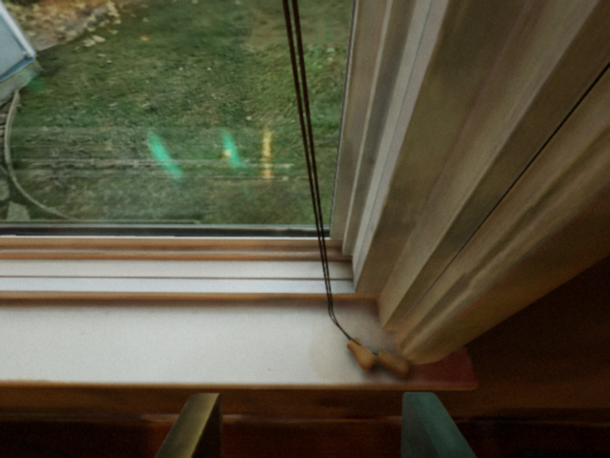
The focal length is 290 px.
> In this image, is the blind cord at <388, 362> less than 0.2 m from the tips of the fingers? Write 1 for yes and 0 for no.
0
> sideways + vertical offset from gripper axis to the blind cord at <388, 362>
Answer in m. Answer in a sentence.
The in-plane displacement from the gripper axis to the blind cord at <388, 362> amounts to 0.082 m right and 0.105 m down.
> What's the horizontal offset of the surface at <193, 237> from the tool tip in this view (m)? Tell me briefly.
Just about 0.135 m left.
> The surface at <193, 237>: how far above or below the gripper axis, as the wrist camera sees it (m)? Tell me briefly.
About 0.012 m up.
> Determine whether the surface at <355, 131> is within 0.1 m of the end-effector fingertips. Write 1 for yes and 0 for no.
0
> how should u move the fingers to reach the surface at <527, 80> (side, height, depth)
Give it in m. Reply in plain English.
To get to the surface at <527, 80>: 0.083 m right, 0.103 m up and 0.045 m forward.
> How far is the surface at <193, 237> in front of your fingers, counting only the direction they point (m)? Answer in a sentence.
That'd be 0.271 m.
